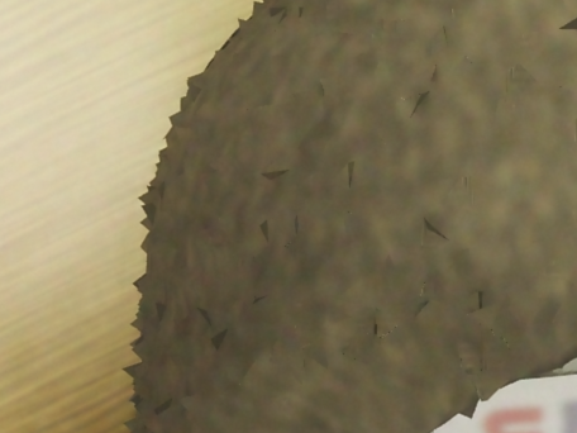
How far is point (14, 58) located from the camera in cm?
38.7

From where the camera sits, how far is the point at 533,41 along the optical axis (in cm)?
9.0

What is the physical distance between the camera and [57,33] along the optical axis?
0.388 metres

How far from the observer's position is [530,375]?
0.085m

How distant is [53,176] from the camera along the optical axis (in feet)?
1.285

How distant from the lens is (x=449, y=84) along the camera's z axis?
3.63 inches

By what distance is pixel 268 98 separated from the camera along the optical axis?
11.0cm

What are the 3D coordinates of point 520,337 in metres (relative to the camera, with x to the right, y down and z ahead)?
(0.014, 0.007, 0.084)

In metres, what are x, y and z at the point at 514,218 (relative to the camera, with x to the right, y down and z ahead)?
(0.014, 0.000, 0.084)

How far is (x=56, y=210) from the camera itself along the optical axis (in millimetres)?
393

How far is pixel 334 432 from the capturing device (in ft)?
0.305
